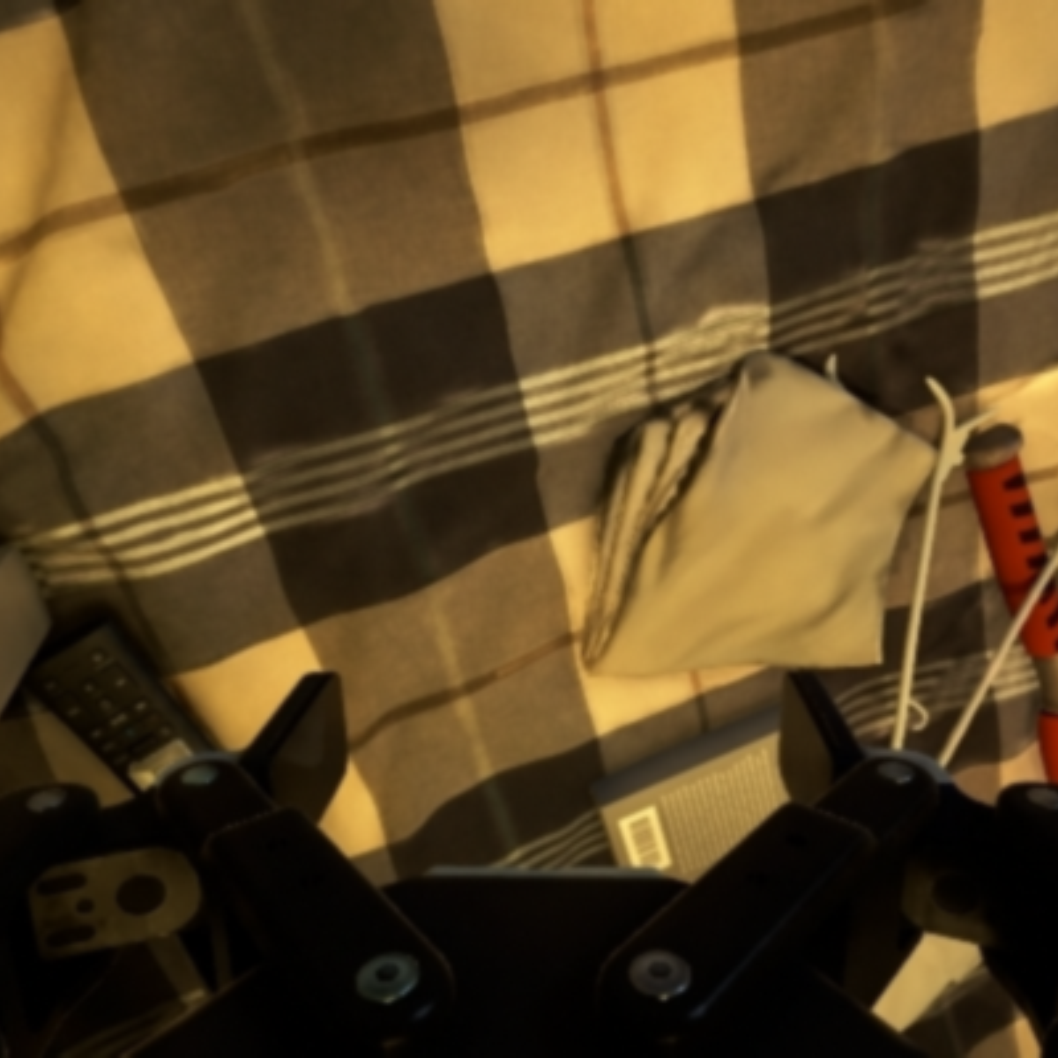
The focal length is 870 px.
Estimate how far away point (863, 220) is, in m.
0.515
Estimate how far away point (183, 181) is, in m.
0.388
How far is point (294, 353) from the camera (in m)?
0.438
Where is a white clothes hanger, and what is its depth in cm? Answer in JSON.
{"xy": [958, 435], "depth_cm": 58.4}
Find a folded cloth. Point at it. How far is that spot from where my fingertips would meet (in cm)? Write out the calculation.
Where the fingertips would meet: at (564, 686), depth ≈ 18.3 cm
Folded cloth: at (773, 551), depth ≈ 54.5 cm
Ahead = object depth - fingertip depth = 54.5 - 18.3 = 36.2 cm
Right of the fingertips ≈ 11.9 cm
Down from the fingertips ≈ -1.9 cm
Distance = sqrt(ahead^2 + right^2 + down^2) = sqrt(36.2^2 + 11.9^2 + (-1.9)^2) = 38.2 cm
